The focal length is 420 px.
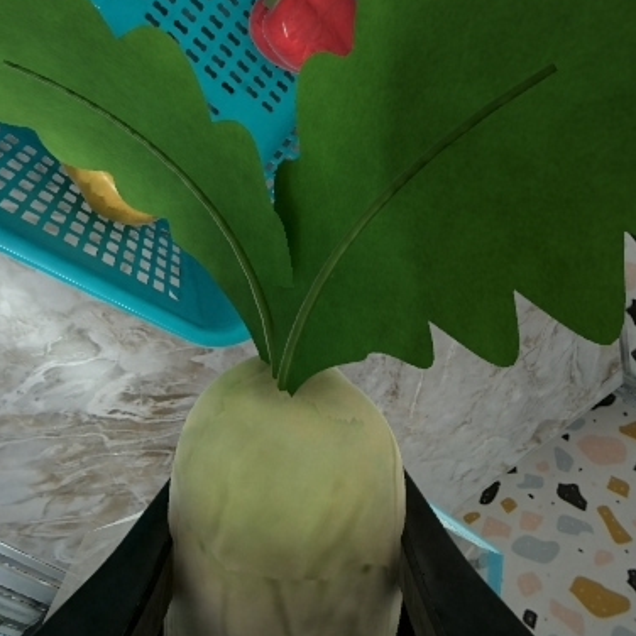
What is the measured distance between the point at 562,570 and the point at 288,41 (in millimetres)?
752

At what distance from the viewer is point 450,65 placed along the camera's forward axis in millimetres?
43

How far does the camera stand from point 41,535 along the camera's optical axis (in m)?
0.405

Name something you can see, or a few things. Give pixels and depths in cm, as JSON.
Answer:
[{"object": "long white vegetable", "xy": [608, 126], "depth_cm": 3.5}]

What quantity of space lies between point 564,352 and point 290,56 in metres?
0.549

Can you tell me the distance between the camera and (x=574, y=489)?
0.702 m

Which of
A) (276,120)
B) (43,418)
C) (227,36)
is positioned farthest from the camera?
(43,418)

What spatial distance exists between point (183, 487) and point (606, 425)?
2.758ft

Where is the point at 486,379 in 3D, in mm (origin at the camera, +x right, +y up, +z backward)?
(215, -75, -564)

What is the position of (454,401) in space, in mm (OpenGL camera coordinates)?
(171, -102, -559)

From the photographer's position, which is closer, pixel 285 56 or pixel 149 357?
pixel 285 56

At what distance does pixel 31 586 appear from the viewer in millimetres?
429

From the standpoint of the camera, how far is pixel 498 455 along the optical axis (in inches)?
26.18

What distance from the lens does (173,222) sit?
85 mm

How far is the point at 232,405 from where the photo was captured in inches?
2.73

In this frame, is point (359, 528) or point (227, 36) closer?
point (359, 528)

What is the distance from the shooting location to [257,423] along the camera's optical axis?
0.067 m

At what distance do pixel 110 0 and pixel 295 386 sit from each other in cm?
28.3
